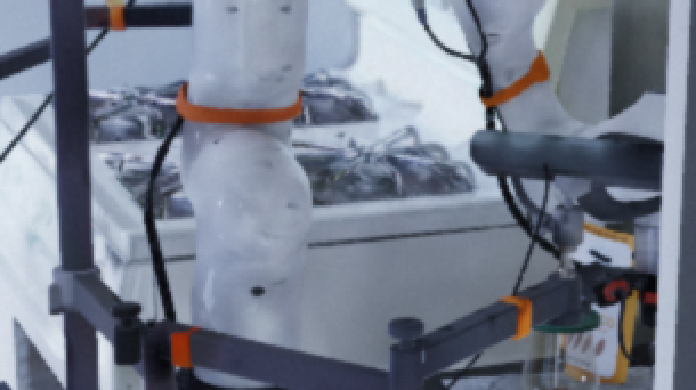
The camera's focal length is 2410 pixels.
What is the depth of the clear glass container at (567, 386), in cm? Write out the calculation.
Physical span ≈ 8.6 cm
Edges: (522, 369), (597, 372)
Apparent span = √((597 - 522)² + (372 - 369)²) = 75 px
Depth = focal length · physical span / apparent span = 2410 · 8.6 / 75 = 276.3 cm
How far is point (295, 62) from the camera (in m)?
2.29
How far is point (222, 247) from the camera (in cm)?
228.1
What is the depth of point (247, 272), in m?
2.31
